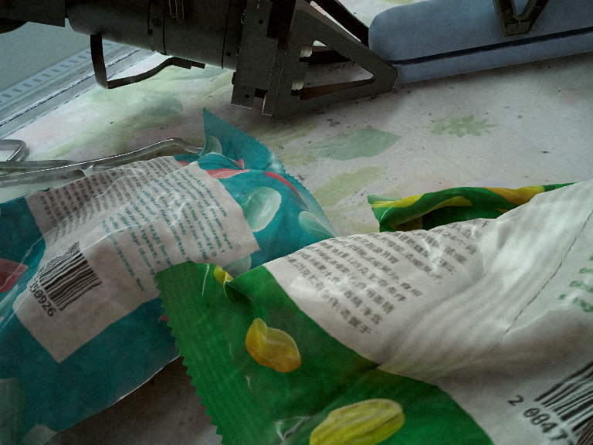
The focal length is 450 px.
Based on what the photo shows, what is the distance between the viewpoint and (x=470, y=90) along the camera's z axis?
27.9 cm

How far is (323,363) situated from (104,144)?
0.886ft

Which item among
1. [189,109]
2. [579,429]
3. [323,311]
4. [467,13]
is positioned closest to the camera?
[579,429]

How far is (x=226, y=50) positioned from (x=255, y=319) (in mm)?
211

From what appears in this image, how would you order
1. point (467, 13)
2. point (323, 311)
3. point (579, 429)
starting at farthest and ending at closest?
point (467, 13) > point (323, 311) > point (579, 429)

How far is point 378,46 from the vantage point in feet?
0.93

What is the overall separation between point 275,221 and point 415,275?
0.210 feet

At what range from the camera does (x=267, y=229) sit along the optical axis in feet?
0.48

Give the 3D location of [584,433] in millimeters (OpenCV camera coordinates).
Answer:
(44, 32, 68)

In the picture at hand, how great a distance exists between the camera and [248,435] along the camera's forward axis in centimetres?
10.8

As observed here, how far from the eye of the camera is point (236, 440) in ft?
0.35

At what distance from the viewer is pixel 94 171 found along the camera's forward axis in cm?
28.1

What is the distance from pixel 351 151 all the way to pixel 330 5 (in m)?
0.13

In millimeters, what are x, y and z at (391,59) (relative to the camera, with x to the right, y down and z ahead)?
(60, -103, 281)

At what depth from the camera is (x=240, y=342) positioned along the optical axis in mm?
119

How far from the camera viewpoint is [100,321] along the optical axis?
0.14m

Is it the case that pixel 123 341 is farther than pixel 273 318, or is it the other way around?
pixel 123 341

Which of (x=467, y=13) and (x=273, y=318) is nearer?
(x=273, y=318)

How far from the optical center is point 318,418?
0.337 feet

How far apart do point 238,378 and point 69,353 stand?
55mm

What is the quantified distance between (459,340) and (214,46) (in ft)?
0.82

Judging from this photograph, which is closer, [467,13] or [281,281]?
[281,281]

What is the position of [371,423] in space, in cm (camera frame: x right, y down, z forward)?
(1.6, 4.3, 9.5)
